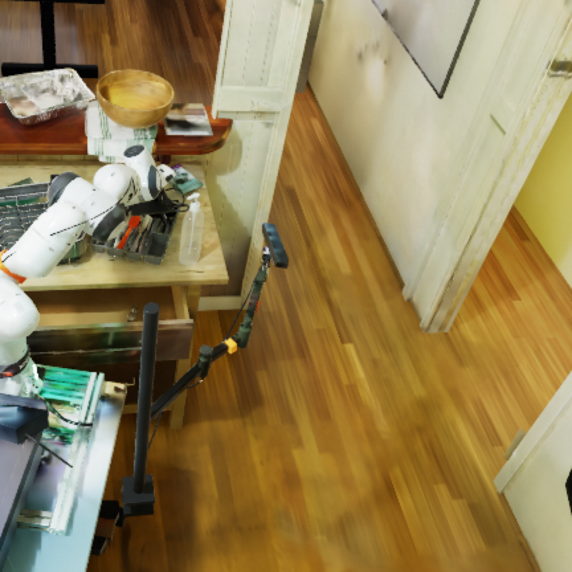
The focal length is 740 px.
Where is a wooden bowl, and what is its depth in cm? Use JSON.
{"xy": [143, 107], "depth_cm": 279.4}
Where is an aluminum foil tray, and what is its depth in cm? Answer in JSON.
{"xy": [81, 95], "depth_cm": 278.7}
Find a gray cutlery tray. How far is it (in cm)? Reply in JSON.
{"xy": [162, 241], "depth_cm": 253.3}
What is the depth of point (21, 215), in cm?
253.4
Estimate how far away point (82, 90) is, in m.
2.78
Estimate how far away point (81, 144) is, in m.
2.63
